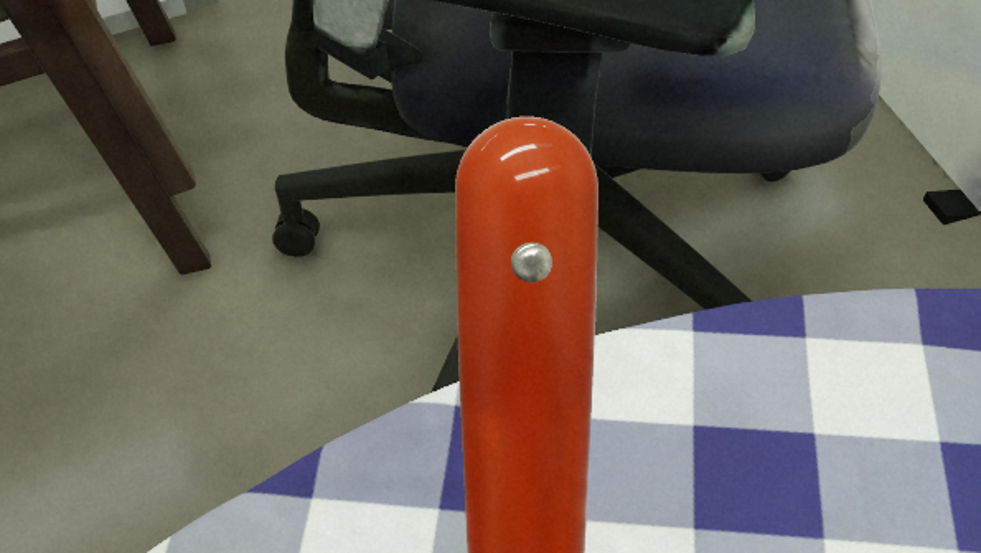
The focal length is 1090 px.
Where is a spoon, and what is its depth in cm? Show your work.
Pixel: (536, 501)
Opposite edges: (465, 493), (588, 493)
Size in the image = 588 - 465 = 123 px
Real size ≈ 1.6 cm
Distance = focal length × real size / size in the image = 1090 × 1.6 / 123 = 14.2 cm
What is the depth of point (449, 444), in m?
0.394
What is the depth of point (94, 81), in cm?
116.3
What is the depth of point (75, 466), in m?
1.237
